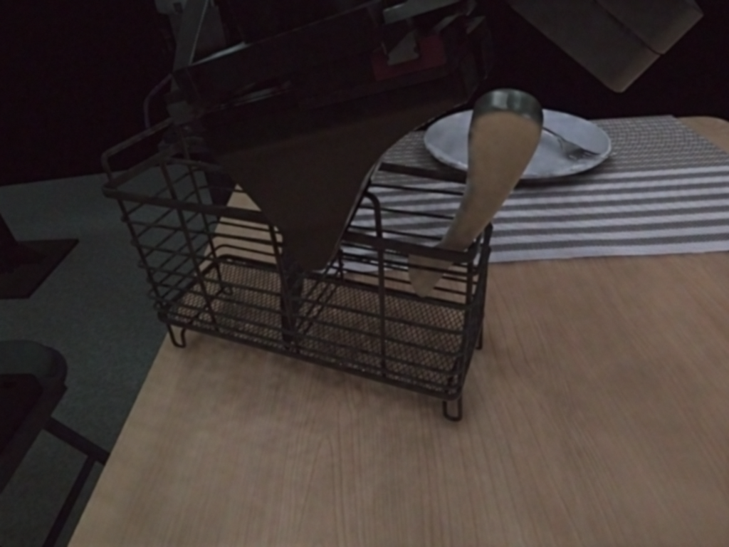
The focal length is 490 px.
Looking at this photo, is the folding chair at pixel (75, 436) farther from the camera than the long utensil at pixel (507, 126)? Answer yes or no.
Yes.
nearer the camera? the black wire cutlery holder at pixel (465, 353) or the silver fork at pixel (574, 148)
Going with the black wire cutlery holder.
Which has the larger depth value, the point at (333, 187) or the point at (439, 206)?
The point at (439, 206) is farther.
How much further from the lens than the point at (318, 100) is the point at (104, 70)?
1333 millimeters behind.
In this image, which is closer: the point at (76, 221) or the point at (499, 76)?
The closer one is the point at (499, 76).
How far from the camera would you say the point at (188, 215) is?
That's 1769 millimeters.
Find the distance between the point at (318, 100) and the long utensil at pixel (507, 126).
Around 64 millimeters, point to point.
